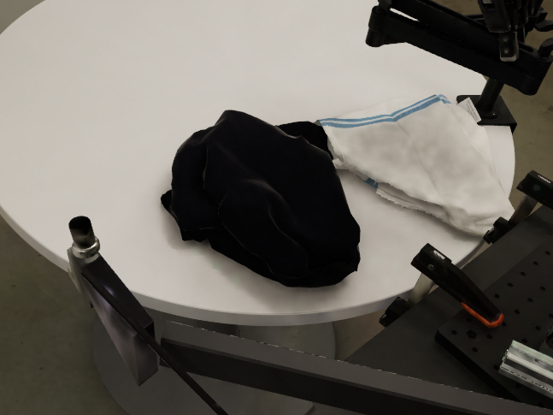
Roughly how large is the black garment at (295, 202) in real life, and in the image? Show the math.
Actual size ≈ 27.1 cm
Edges: (176, 152), (360, 230)
Size in pixels = √((360 − 176)² + (230 − 152)²) = 200 px
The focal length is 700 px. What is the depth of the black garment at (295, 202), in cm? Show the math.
Depth = focal length × actual size ÷ size in pixels = 700 × 27.1 ÷ 200 = 94.8 cm
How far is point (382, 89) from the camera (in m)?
1.225
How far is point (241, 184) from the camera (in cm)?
90.0
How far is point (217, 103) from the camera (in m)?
1.159
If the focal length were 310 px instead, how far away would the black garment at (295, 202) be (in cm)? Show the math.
Depth = focal length × actual size ÷ size in pixels = 310 × 27.1 ÷ 200 = 42.0 cm
